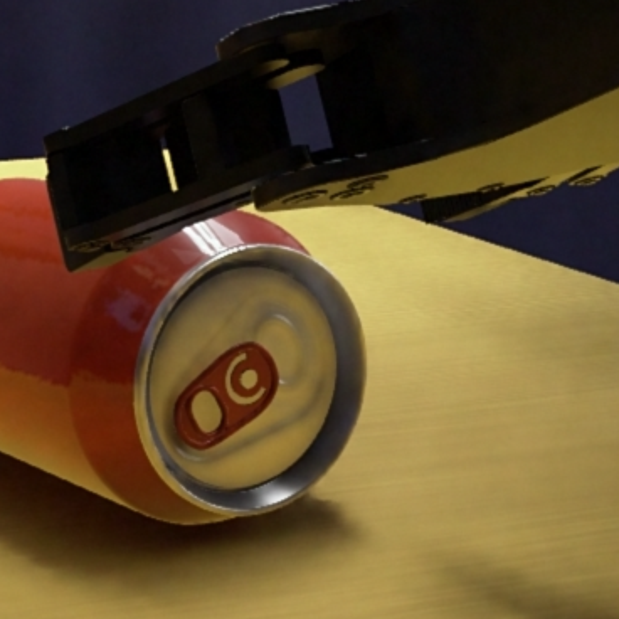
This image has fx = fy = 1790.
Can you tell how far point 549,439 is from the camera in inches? 16.7
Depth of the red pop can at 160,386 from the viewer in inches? 13.5
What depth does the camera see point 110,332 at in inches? 13.5
